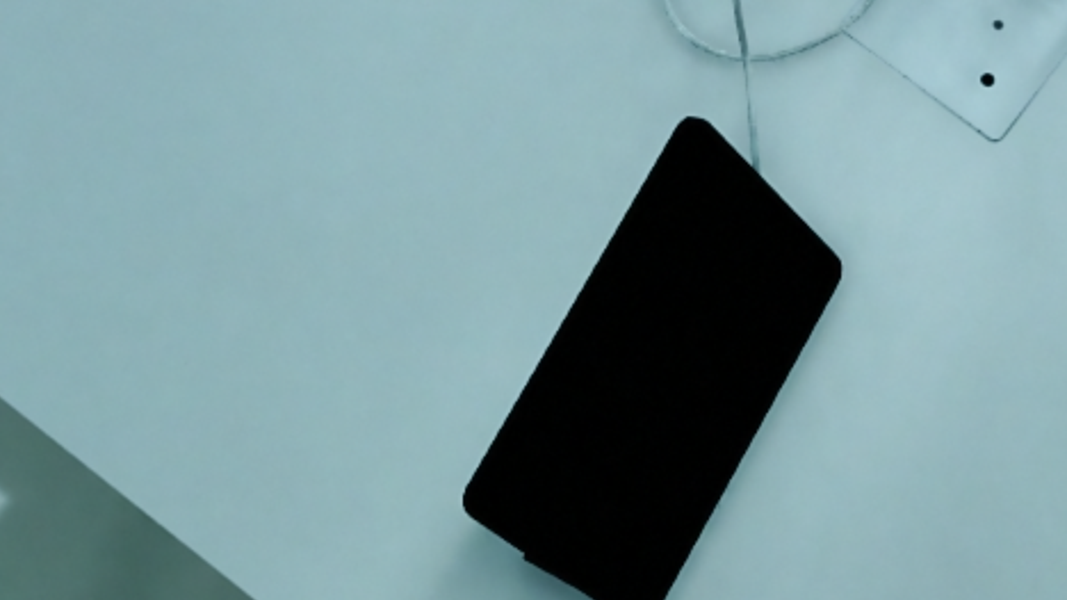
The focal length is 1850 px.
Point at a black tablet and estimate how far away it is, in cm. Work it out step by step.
Position in the image: (730, 309)
Edges: (548, 572), (772, 187)
Span in pixels = sqrt((772 - 548)^2 + (572 - 187)^2) = 445 px
True span ≈ 23.2 cm
Distance = focal length * true span / span in pixels = 1850 * 23.2 / 445 = 96.4 cm
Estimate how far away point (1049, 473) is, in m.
1.01
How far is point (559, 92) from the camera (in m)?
1.04
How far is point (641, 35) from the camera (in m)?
1.05
